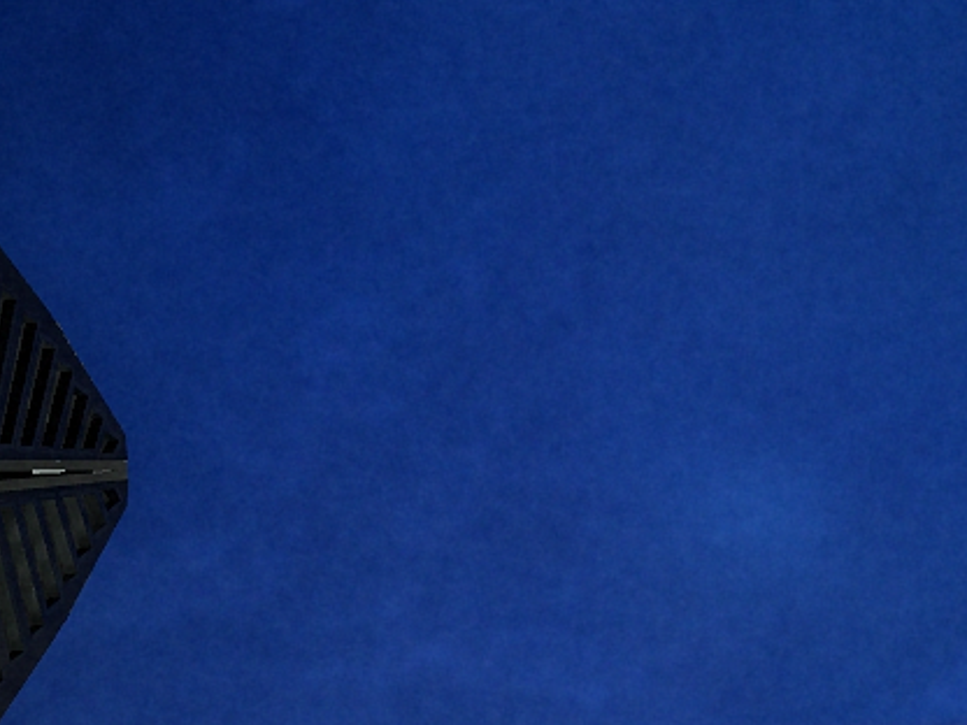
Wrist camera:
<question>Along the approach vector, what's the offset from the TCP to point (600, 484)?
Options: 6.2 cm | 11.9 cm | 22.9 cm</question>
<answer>6.2 cm</answer>
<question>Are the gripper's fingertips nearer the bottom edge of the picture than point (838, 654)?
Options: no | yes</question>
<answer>no</answer>
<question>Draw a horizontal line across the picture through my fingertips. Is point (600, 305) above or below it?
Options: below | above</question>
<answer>above</answer>
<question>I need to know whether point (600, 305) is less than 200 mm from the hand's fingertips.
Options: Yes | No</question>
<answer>Yes</answer>
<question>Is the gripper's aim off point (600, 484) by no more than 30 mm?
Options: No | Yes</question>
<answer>No</answer>
